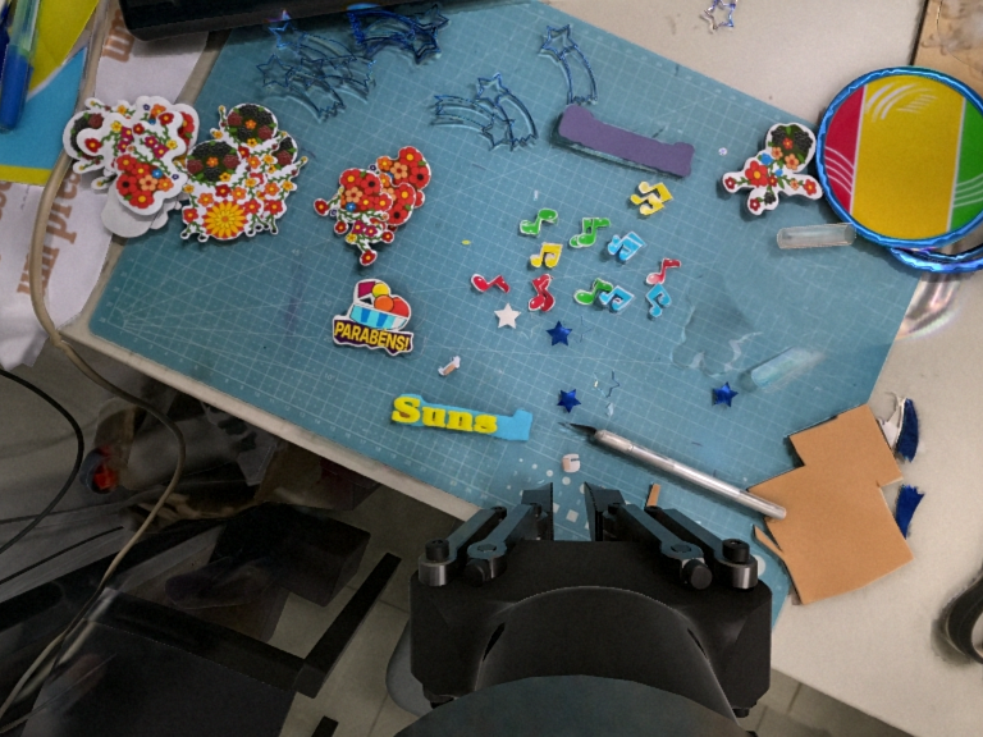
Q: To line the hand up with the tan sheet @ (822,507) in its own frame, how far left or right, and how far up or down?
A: right by 153 mm / down by 23 mm
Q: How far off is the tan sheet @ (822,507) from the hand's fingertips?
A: 161 mm
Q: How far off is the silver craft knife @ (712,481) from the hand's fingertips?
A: 93 mm
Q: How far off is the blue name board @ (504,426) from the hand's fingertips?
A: 58 mm
